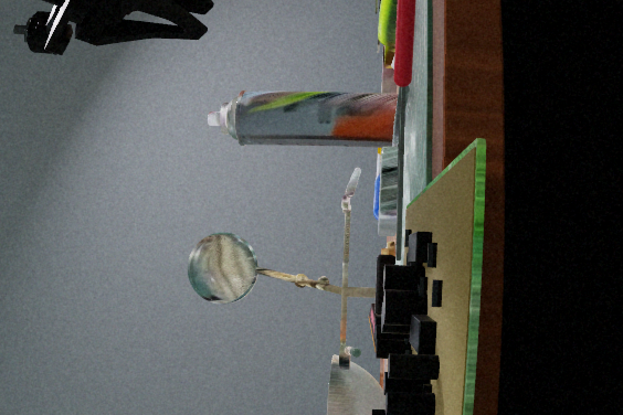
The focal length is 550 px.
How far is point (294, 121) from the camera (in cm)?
42.0
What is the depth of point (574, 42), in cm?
75.2
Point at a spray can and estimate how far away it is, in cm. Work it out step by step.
Position in the image: (336, 117)
Opposite edges: (302, 91), (302, 145)
Apparent size = 145 − 91 = 54 px
Physical size ≈ 4.4 cm
Distance = focal length × physical size / apparent size = 550 × 4.4 / 54 = 44.8 cm
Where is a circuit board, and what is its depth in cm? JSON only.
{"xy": [423, 361], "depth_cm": 12.1}
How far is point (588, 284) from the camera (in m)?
0.744
